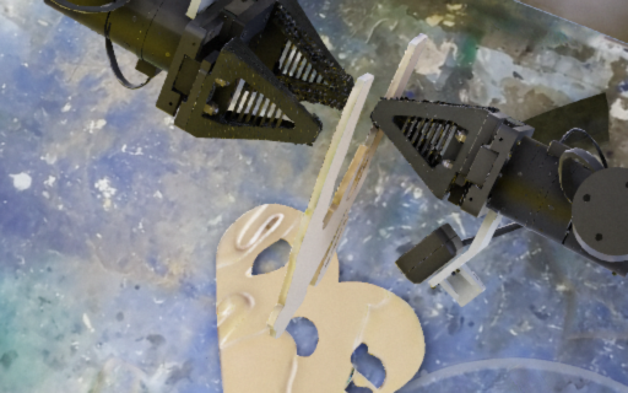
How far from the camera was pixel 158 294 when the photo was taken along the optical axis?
59.65 inches

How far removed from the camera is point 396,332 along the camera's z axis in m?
1.508

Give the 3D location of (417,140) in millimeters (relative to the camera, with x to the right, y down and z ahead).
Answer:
(74, -40, 1313)

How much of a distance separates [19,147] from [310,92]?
0.398 metres

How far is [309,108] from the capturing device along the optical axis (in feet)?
5.049

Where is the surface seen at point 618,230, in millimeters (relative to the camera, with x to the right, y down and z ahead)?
(193, 21, 1171)

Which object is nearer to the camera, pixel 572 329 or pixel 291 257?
pixel 291 257

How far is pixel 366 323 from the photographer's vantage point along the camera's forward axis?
4.949 feet

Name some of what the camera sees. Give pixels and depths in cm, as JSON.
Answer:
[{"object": "tan cutout", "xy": [317, 232], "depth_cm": 124.3}]

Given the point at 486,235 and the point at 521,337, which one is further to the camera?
the point at 521,337

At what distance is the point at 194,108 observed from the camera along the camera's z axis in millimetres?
1150

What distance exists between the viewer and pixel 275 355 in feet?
4.935

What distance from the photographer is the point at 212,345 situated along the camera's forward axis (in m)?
1.509

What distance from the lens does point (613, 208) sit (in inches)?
46.17

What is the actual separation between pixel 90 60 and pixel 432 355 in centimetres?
37.5

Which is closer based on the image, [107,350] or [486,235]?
[486,235]

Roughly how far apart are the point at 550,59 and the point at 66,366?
47.4 centimetres

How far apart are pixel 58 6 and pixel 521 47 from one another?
0.488 meters
